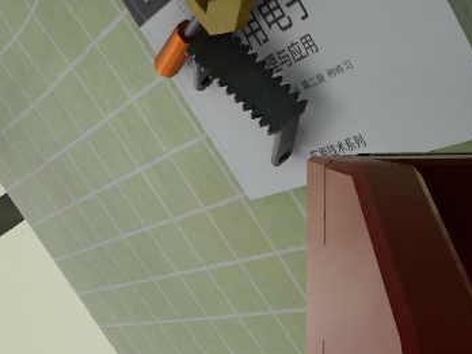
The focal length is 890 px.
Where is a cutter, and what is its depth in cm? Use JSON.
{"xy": [242, 65], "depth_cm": 36.9}
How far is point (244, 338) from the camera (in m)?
0.609
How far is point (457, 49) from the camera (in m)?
0.287
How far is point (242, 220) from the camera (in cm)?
51.1
